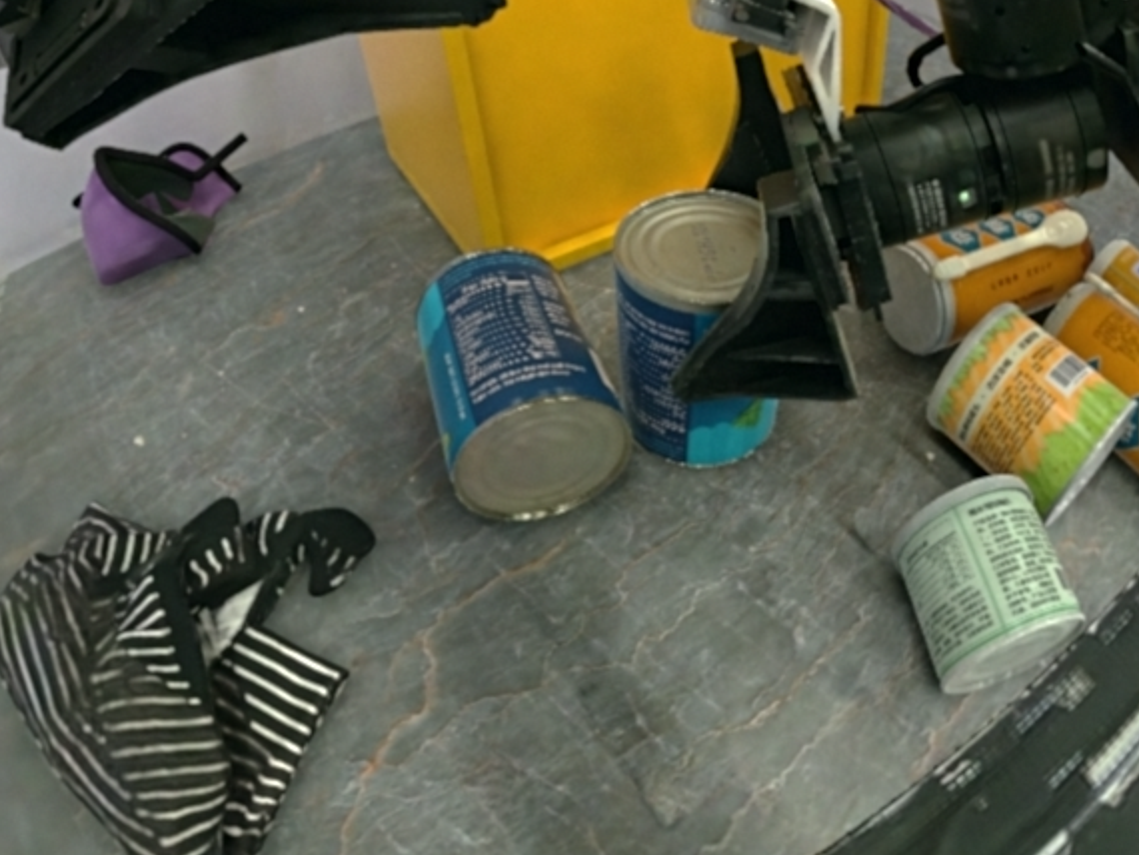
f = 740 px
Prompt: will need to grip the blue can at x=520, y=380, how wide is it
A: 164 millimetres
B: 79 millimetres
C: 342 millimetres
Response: B

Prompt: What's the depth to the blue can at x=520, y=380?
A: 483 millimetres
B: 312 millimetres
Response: B

